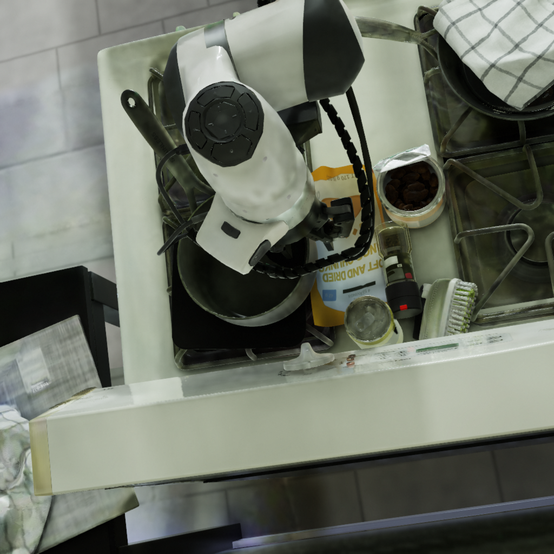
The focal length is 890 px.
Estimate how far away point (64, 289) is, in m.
1.45
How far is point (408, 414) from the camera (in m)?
0.85
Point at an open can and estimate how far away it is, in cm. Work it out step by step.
Pixel: (408, 217)
Edges: (398, 151), (425, 225)
Size in pixels = sqrt((425 - 398)^2 + (225 - 151)^2) = 79 px
Real size ≈ 10.2 cm
Distance = focal length * real size / size in pixels = 890 * 10.2 / 79 = 114.9 cm
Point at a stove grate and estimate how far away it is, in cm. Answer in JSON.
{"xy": [489, 185], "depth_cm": 112.0}
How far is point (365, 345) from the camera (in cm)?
101.9
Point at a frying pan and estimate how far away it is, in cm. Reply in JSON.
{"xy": [453, 73], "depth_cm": 113.5}
